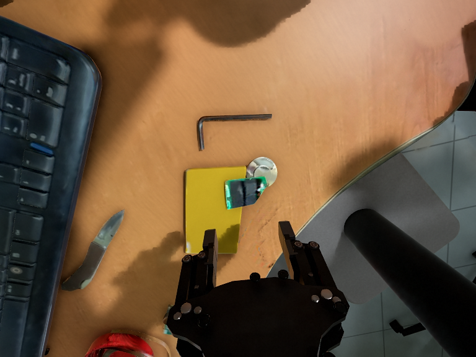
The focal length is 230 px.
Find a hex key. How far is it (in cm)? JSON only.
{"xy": [213, 117], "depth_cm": 21.2}
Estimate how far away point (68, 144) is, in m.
0.205
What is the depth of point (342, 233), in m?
0.775
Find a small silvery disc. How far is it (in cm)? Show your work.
Position in the image: (260, 168)
Endpoints: (248, 163), (276, 176)
Size in the image = √((276 - 248)² + (176 - 163)²) = 31 px
Physical size ≈ 3.1 cm
Distance = focal length × physical size / size in the image = 230 × 3.1 / 31 = 23.0 cm
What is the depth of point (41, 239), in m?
0.230
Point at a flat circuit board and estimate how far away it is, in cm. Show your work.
Position in the image: (255, 185)
Endpoints: (225, 194), (263, 191)
Size in the image = √((263 - 225)² + (194 - 191)²) = 38 px
Physical size ≈ 3.8 cm
Distance = focal length × physical size / size in the image = 230 × 3.8 / 38 = 23.0 cm
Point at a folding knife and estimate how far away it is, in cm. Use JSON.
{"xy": [80, 281], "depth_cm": 26.3}
